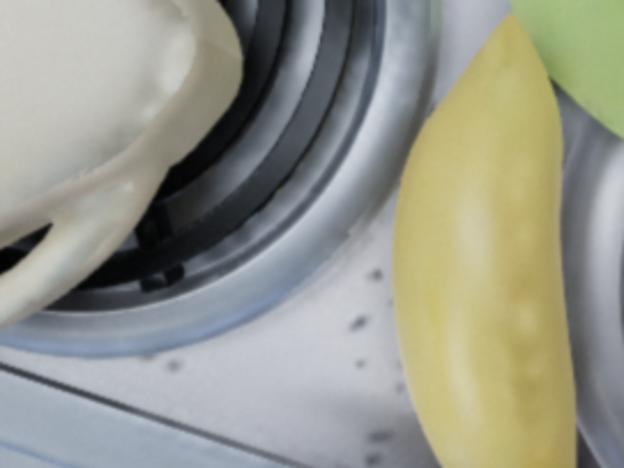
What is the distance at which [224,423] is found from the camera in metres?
0.152

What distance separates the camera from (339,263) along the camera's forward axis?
14.5 centimetres

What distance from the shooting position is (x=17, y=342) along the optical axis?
0.470 ft

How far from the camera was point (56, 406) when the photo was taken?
153 mm

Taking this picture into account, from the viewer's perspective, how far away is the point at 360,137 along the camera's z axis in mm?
128

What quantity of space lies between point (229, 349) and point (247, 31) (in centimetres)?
6.6

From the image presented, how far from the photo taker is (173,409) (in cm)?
15.3

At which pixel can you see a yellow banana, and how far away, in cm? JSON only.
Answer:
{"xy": [459, 289], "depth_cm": 11.0}

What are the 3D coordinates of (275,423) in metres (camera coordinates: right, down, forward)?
(-0.007, 0.038, 0.151)

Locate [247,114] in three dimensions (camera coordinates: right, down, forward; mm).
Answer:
(-11, -22, 124)

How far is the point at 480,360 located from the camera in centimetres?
11.1

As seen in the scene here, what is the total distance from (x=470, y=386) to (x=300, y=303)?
4.5 cm

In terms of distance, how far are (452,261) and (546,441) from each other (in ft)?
0.117

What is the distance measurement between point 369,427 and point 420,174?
0.196ft

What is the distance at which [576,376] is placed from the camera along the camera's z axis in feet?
0.438
